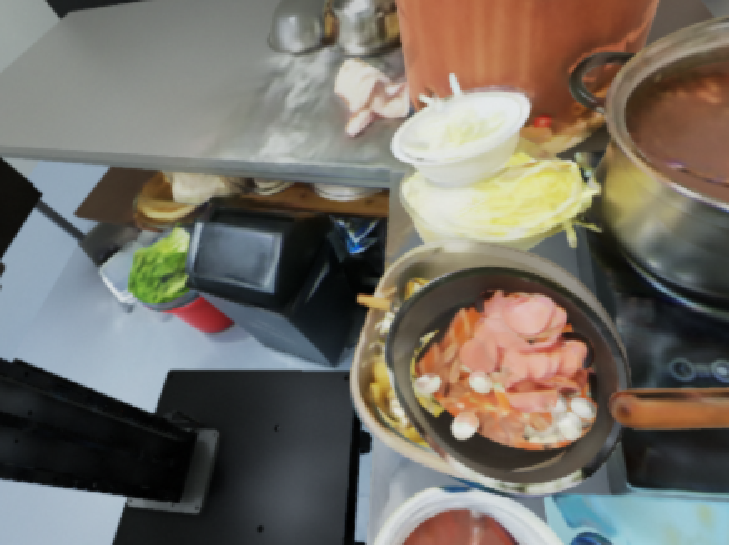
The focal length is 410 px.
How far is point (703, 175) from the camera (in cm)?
38.0
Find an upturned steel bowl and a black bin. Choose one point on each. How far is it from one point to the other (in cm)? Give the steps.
Upturned steel bowl: pixel (294, 9), depth ~ 104.9 cm
Black bin: pixel (322, 312), depth ~ 116.2 cm
Gap in the image plane ~ 78.8 cm
Depth gap = 116.2 - 104.9 = 11.3 cm
Total distance = sqrt(gap in the image plane**2 + depth gap**2) = sqrt(78.8**2 + 11.3**2) = 79.6 cm
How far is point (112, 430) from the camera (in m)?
0.769
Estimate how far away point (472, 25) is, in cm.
50.9
